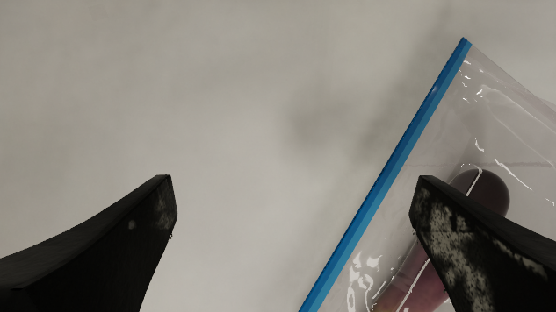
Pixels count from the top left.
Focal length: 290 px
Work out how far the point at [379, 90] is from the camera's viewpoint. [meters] The camera is 0.256 meters from the point at [379, 90].
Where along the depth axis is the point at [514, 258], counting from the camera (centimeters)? About 7.1 centimeters from the camera.
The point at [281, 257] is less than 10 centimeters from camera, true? No
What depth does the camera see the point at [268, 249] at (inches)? 9.1 inches.
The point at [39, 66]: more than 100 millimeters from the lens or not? Yes
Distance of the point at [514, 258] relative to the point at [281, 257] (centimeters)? About 18.0 centimeters.
